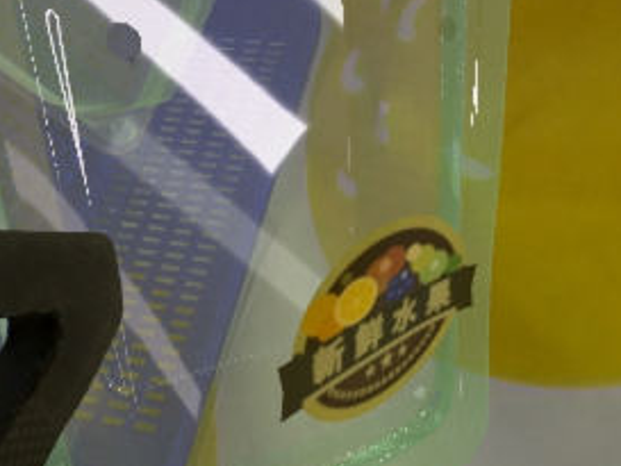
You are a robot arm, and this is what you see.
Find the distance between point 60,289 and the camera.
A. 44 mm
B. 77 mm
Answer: B. 77 mm
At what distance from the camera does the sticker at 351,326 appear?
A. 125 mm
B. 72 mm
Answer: A. 125 mm
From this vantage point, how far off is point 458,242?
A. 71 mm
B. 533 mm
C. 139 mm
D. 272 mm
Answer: C. 139 mm
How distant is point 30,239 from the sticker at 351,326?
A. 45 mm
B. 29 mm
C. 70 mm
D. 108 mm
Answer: C. 70 mm
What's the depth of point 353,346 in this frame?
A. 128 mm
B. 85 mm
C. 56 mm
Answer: A. 128 mm
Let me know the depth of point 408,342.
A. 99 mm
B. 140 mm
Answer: B. 140 mm
